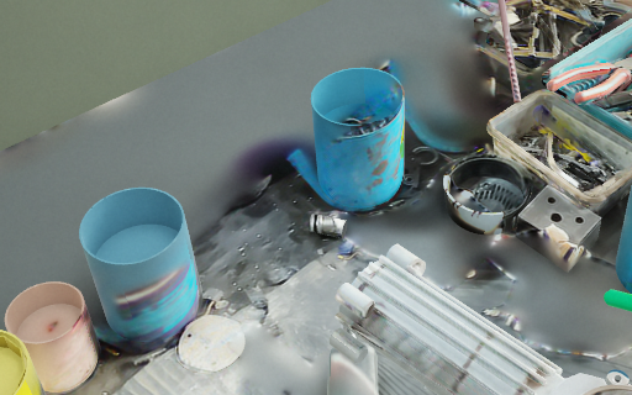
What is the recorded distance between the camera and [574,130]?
117.8 cm

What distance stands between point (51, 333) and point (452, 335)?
1.497 feet

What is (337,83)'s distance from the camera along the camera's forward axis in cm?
114.2

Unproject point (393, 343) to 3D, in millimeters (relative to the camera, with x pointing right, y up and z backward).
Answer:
(56, -106, -725)

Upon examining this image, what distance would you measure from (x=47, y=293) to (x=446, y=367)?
1.532 ft

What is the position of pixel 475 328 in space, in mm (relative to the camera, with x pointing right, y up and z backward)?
(114, -94, -713)

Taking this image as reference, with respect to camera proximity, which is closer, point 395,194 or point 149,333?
point 149,333

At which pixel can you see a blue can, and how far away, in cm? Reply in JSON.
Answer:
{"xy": [354, 119], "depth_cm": 114.9}

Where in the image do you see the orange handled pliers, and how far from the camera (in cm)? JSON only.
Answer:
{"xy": [621, 77], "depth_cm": 119.3}

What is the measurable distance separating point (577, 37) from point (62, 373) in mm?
749

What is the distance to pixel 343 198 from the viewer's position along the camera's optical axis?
3.736 feet

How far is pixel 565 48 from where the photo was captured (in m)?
1.270

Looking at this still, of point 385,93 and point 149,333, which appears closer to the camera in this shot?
point 149,333

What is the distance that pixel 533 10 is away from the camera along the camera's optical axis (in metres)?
1.314

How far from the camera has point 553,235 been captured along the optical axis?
1046 mm

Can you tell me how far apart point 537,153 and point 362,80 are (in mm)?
219

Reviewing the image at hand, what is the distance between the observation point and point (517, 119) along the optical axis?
46.64 inches

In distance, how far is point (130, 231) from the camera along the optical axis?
104.3 cm

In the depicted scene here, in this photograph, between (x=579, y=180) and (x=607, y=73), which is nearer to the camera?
(x=579, y=180)
